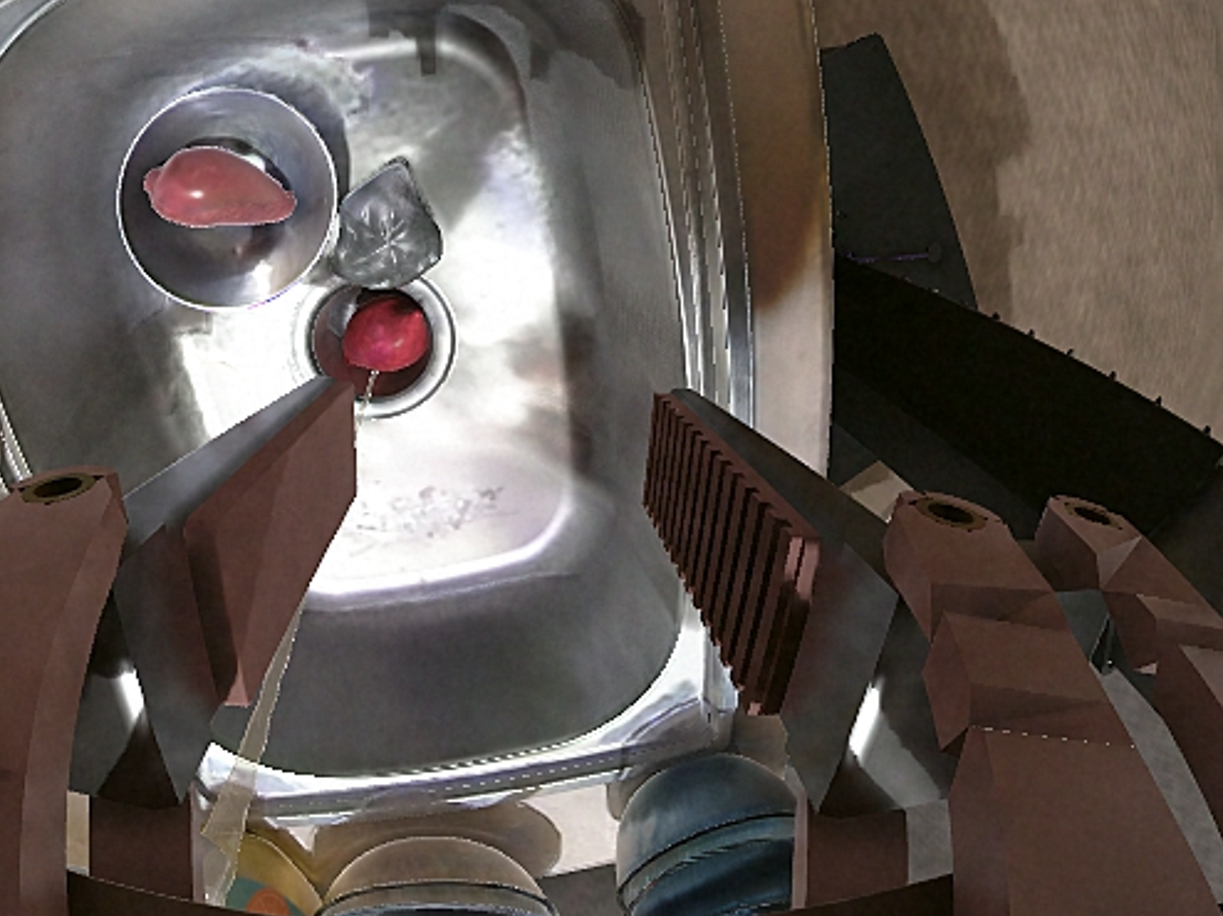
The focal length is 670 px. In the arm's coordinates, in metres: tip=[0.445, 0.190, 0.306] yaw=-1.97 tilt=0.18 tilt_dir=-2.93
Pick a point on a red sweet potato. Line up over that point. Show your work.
Red sweet potato: at (189, 184)
Spot straight below the gripper: (452, 222)
Error right in the picture ≈ -0.147 m
Error up in the picture ≈ 0.034 m
Picture right, in the arm's axes = (cos(yaw), sin(yaw)) = (cos(-1.97), sin(-1.97)) = (-0.389, -0.921)
Picture up, in the arm's axes = (-sin(yaw), cos(yaw)) = (0.921, -0.389)
Move = error right × picture right + error up × picture up = -0.147 × (-0.389, -0.921) + 0.034 × (0.921, -0.389) = (0.088, 0.122) m
Goal = tip + move = (0.445, 0.190) + (0.088, 0.122) = (0.533, 0.312) m
Length of the move = √(0.088² + 0.122²) = 0.150 m
Lined up before moving (within 0.02 m)? 0.150 ≥ 0.02, so no
